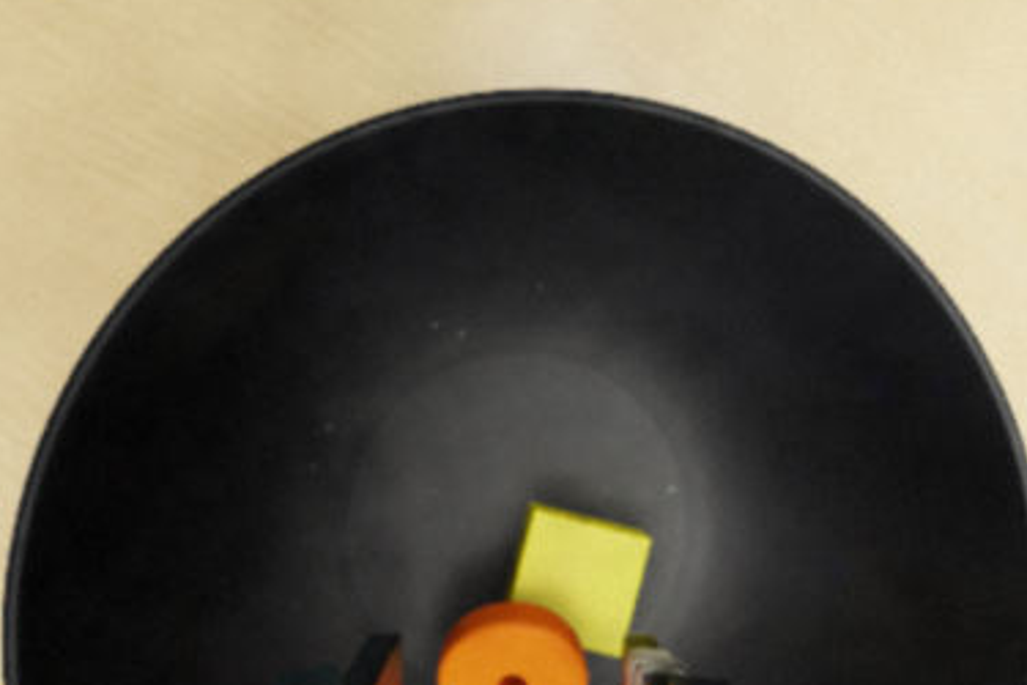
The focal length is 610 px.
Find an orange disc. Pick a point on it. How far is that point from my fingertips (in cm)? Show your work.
Where the fingertips would meet: at (511, 675), depth ≈ 14.2 cm
Orange disc: at (532, 664), depth ≈ 14.3 cm
Forward = object depth - fingertip depth = 14.3 - 14.2 = 0.1 cm
Right of the fingertips ≈ 0.5 cm
Down from the fingertips ≈ -0.2 cm
Total distance = sqrt(forward^2 + right^2 + down^2) = sqrt(0.1^2 + 0.5^2 + (-0.2)^2) = 0.5 cm
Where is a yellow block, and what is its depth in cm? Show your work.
Pixel: (565, 579)
Opposite edges: (512, 562), (637, 596)
Apparent size = sqrt((637 - 512)^2 + (596 - 562)^2) = 130 px
Actual size ≈ 3.3 cm
Distance = focal length * actual size / apparent size = 610 * 3.3 / 130 = 15.5 cm
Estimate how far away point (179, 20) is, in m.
0.159
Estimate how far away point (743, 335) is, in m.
0.148
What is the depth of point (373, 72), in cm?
16.3
